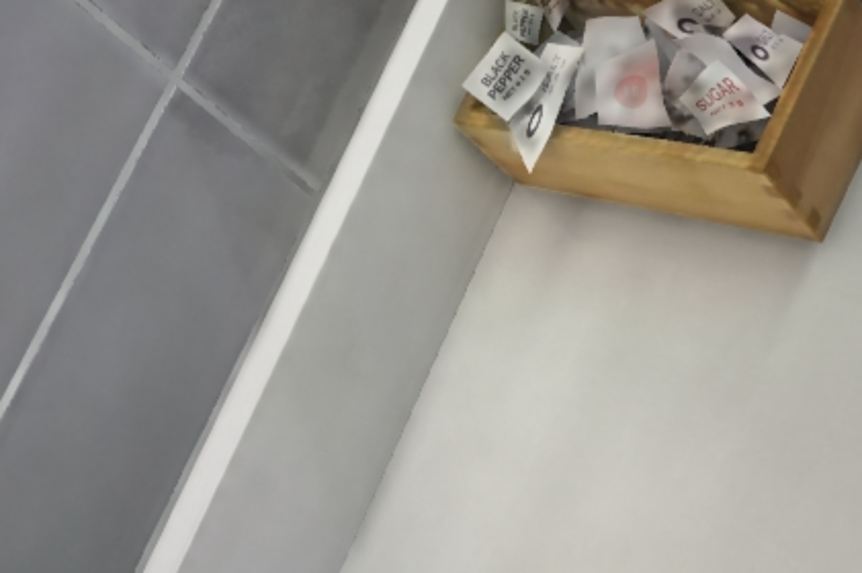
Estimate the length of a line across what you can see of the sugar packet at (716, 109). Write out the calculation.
Physical size ≈ 2.4 cm
Edge pixels: (700, 124), (745, 85)
Size in pixels = sqrt((745 - 700)^2 + (124 - 85)^2) = 60 px
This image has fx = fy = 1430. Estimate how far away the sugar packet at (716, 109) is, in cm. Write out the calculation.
Distance = focal length * physical size / size in pixels = 1430 * 2.4 / 60 = 57.2 cm
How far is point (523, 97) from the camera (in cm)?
65.9
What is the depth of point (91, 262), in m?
0.59
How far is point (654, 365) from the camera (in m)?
0.63
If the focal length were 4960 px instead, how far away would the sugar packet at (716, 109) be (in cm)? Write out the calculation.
Distance = focal length * physical size / size in pixels = 4960 * 2.4 / 60 = 198.4 cm
